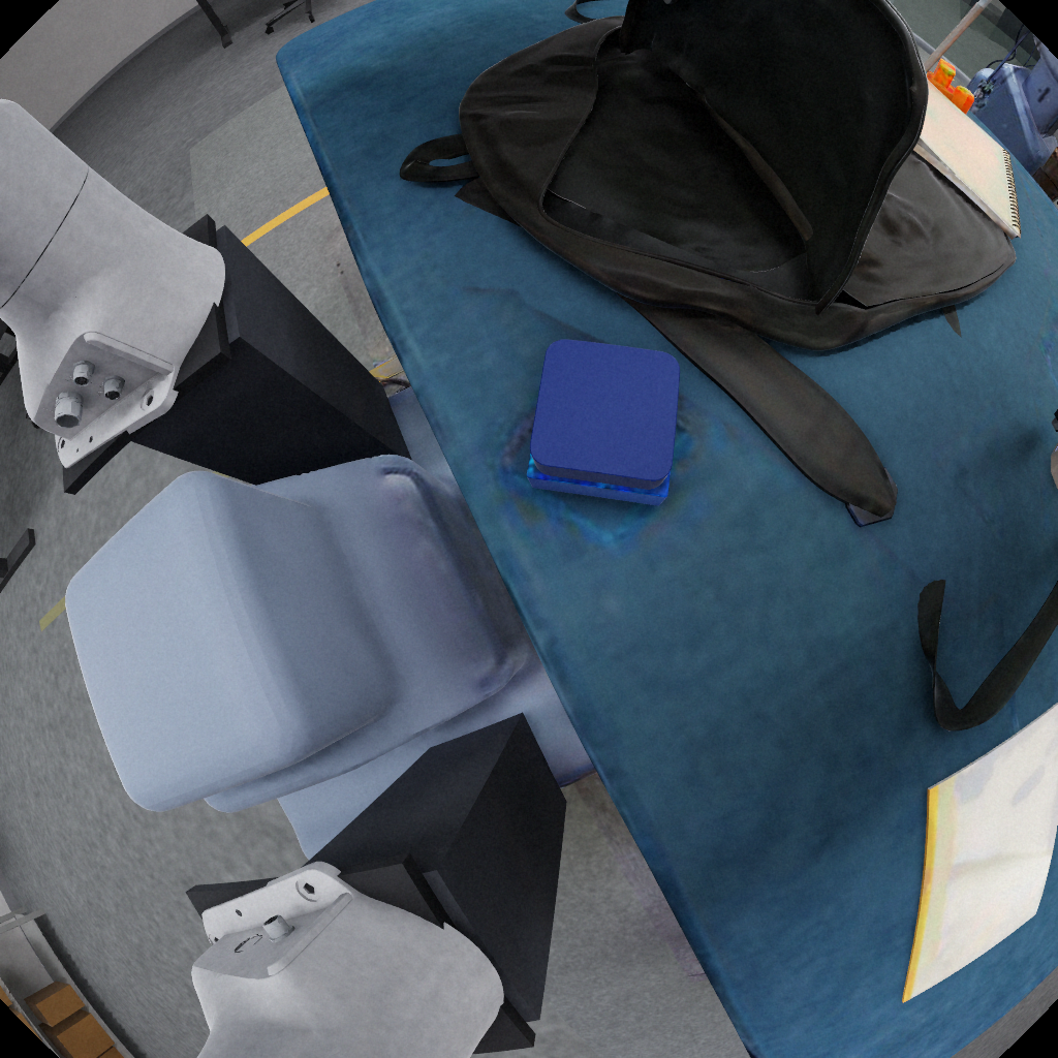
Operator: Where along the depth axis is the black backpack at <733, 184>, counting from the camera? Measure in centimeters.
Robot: 24.0cm
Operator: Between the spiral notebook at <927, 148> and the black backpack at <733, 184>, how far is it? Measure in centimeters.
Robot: 20.6cm
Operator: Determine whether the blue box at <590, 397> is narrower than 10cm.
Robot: yes
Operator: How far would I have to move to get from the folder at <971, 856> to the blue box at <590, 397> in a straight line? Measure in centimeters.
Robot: 38.4cm
